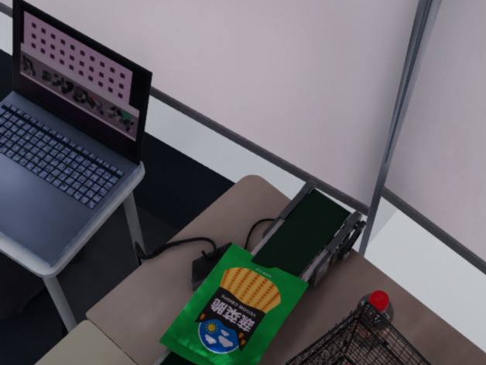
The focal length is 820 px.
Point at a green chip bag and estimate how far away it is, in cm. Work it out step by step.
Location: (246, 290)
Edge pixels: (197, 289), (273, 338)
Span in pixels = √((273 - 197)² + (338 - 289)²) = 90 px
Physical span ≈ 14.5 cm
Depth = focal length · physical span / span in pixels = 820 · 14.5 / 90 = 132.1 cm
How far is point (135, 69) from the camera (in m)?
1.59
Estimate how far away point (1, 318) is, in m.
2.11
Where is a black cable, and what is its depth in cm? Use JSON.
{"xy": [159, 250], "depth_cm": 144.3}
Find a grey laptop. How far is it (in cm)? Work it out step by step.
Location: (102, 108)
Edge pixels: (56, 262), (82, 33)
Span in pixels = √((82 - 56)² + (262 - 33)²) = 230 px
Physical span ≈ 45.4 cm
Depth = focal length · physical span / span in pixels = 820 · 45.4 / 230 = 161.9 cm
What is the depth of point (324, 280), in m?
1.44
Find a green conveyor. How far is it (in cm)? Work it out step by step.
Location: (302, 248)
Edge pixels: (276, 217), (341, 261)
Span in pixels = √((341 - 276)² + (261 - 217)²) = 78 px
Physical span ≈ 13.8 cm
Depth = focal length · physical span / span in pixels = 820 · 13.8 / 78 = 145.1 cm
